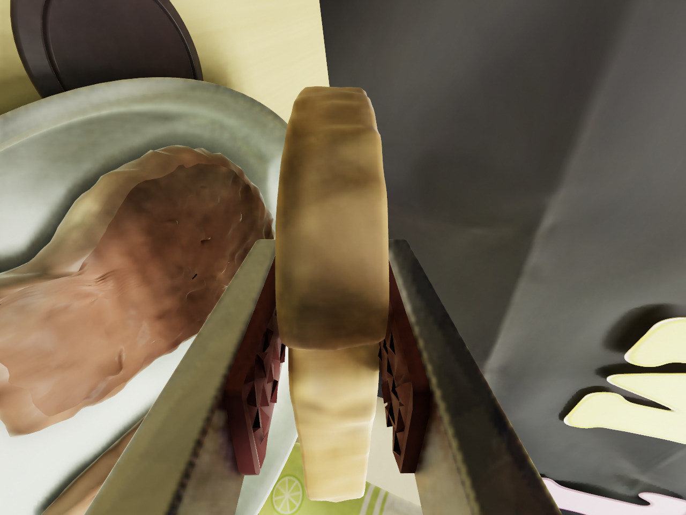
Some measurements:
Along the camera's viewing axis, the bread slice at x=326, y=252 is 45 millimetres out.
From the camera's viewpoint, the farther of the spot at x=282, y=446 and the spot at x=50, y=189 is the spot at x=282, y=446.
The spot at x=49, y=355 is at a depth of 77 millimetres.
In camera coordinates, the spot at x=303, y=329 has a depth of 47 millimetres.
